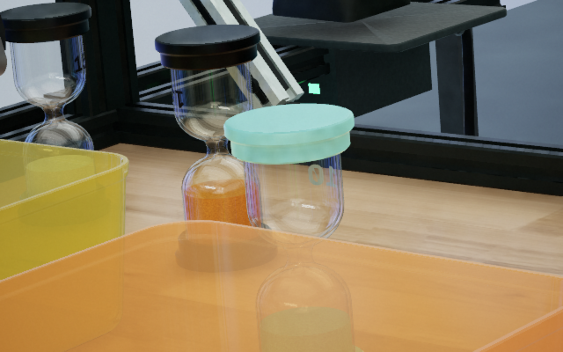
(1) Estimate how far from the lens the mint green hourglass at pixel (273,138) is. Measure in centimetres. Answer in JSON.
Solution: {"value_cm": 72.5}
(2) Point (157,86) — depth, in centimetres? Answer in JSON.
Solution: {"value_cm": 122.2}
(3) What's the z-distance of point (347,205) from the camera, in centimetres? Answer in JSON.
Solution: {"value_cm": 101.3}
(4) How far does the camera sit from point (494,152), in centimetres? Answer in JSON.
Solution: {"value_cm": 101.4}
